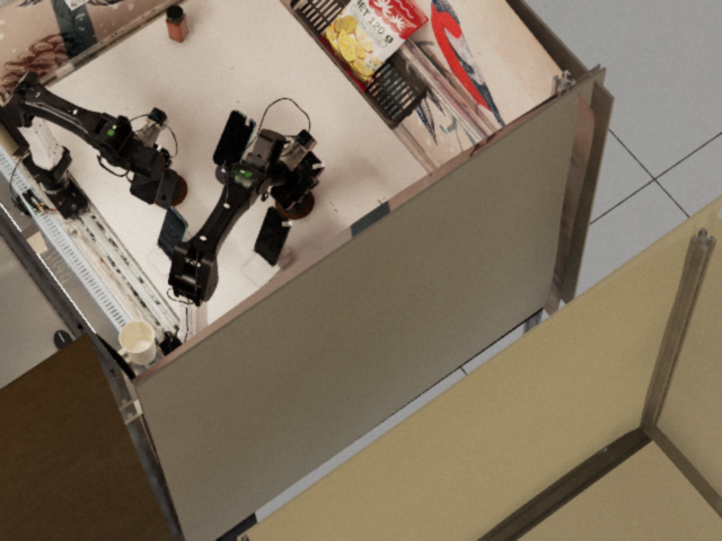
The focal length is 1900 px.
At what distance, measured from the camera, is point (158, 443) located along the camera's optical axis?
366.3cm

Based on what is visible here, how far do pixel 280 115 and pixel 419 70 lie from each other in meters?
0.552

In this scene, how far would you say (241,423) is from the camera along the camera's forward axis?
12.673ft

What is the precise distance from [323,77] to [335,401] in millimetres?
984

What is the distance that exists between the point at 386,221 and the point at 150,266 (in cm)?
114.9

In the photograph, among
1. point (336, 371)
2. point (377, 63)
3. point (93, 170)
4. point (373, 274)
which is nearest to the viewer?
point (373, 274)

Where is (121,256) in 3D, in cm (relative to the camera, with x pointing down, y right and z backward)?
(-3.4, -57.4, -454.4)

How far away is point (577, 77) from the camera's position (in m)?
3.691

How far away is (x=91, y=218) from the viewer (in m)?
4.589

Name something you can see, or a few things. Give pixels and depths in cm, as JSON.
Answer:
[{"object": "white mug", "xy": [130, 338], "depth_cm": 439.9}, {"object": "dark grey basket", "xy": [412, 78], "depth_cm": 428.2}, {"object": "white phone stand", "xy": [262, 273], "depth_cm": 450.3}, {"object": "black phone", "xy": [275, 219], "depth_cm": 439.2}, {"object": "reddish-brown spice jar", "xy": [177, 34], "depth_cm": 475.0}]

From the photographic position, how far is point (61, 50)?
15.676 feet

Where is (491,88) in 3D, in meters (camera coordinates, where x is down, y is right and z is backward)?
(-0.392, 0.280, -4.080)

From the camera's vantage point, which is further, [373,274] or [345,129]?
[345,129]

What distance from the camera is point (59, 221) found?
4.588 metres

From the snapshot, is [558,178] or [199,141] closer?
[558,178]

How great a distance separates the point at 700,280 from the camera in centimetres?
361.2

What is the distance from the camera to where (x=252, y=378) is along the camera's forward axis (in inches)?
145.93

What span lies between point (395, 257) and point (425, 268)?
0.166m
